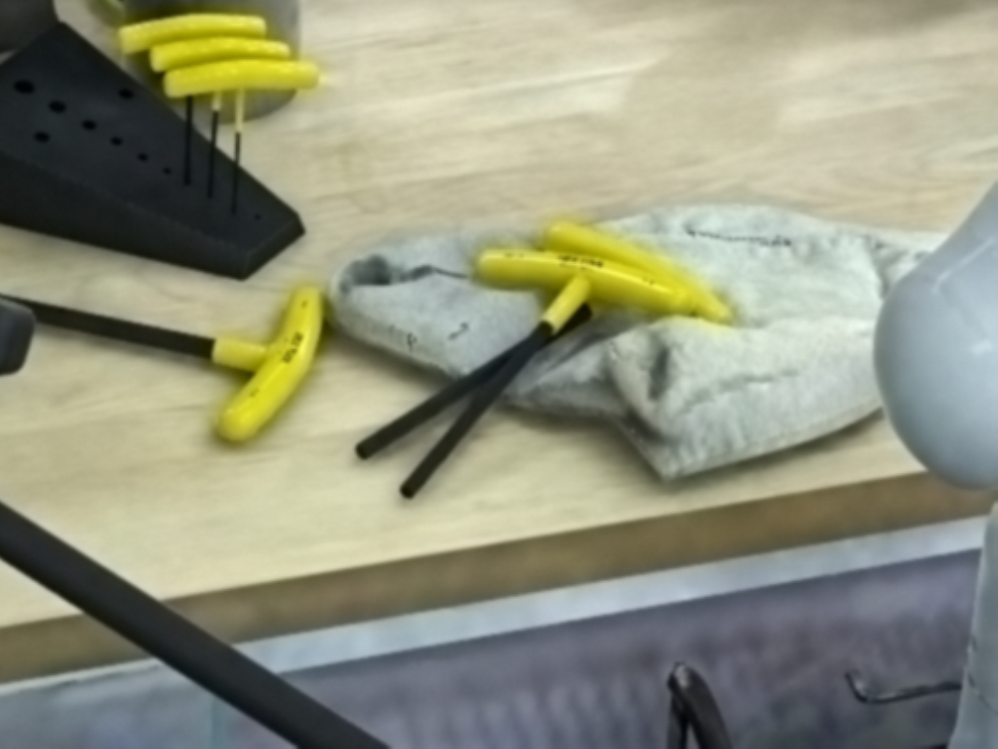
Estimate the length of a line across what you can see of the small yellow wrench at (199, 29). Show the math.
True span ≈ 7.9 cm
Opposite edges: (116, 38), (265, 22)
Span in pixels = √((265 − 116)² + (38 − 22)²) = 150 px
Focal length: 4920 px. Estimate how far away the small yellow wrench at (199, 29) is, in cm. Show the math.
Distance from the camera = focal length × true span / span in pixels = 4920 × 7.9 / 150 = 259.1 cm
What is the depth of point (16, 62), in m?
2.694
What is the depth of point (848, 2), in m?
2.866
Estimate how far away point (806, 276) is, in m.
2.554
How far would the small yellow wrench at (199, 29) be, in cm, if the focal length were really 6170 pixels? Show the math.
Distance from the camera = focal length × true span / span in pixels = 6170 × 7.9 / 150 = 325.0 cm
